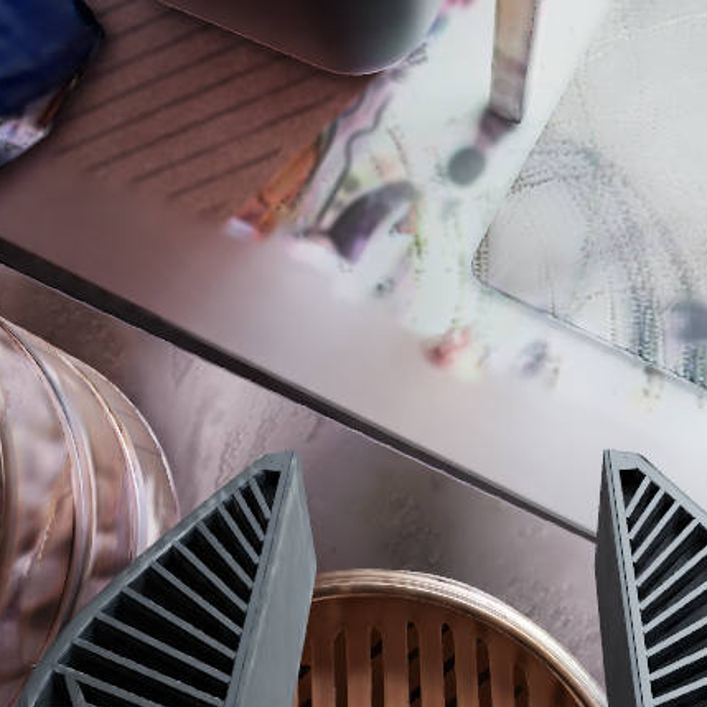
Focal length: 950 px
### Compute the distance from the fingertips to the basket seen at x=543, y=658.
[A] 14.7 inches [B] 8.0 inches [C] 2.4 inches [D] 4.4 inches
B

### distance gripper fingertips→pixel x=210, y=450?
[A] 14.1 inches [B] 8.5 inches [C] 23.5 inches [D] 5.1 inches
A

### From the tips of the fingers, how far forward along the approach axis is pixel x=25, y=422?
[A] 10.1 inches [B] 2.5 inches [C] 1.2 inches [D] 5.0 inches
D

### Along the approach vector, what's the offset from the TCP to pixel x=103, y=477?
[A] 6.2 inches [B] 3.5 inches [C] 19.4 inches [D] 10.9 inches
A

### Is pixel x=103, y=477 positioned to the left or right of the gripper in this frame?
[A] left [B] right
A

